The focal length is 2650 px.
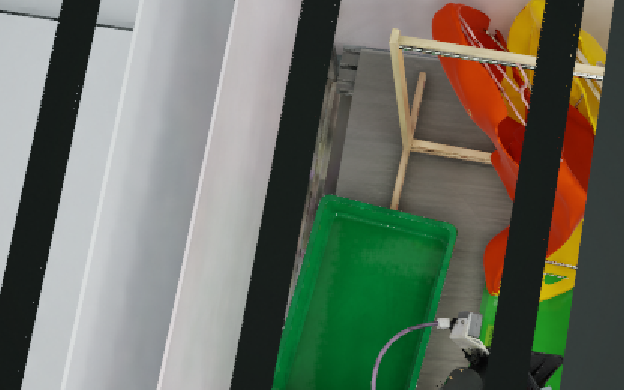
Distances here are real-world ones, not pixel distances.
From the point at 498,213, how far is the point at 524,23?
1.248ft

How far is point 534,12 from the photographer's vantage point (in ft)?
14.34

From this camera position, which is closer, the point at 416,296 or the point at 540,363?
the point at 540,363

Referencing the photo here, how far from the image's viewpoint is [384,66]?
189.41 inches

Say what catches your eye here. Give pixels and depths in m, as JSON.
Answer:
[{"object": "wooden clothes rack", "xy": [410, 44], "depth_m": 4.177}]

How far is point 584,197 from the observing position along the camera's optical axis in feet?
14.13

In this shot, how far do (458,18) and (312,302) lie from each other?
2.031ft

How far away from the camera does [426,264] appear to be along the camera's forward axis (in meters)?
4.70

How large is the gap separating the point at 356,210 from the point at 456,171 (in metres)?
0.20

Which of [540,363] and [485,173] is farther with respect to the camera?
[485,173]

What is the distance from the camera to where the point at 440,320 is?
13.796ft

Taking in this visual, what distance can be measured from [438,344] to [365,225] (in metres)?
0.25

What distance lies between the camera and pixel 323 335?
4671mm

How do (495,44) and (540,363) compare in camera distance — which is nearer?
(540,363)

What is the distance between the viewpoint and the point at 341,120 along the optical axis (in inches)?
190.30

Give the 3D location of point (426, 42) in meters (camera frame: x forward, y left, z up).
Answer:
(4.174, -0.181, 0.240)

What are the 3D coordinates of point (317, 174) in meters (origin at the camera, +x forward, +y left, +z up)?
(4.906, -0.010, 0.037)

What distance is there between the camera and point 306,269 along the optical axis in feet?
15.21
